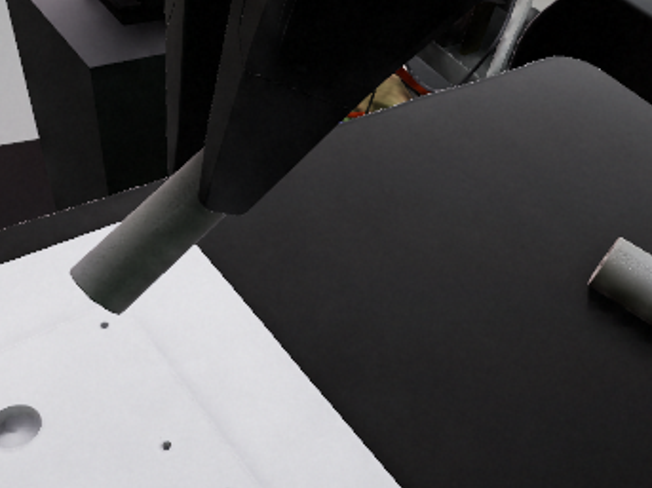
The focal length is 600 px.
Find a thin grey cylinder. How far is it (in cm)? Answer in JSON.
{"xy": [143, 257], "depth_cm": 13.4}
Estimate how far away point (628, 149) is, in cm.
48.1
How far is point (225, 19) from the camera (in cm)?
13.9
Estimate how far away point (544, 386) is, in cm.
30.9
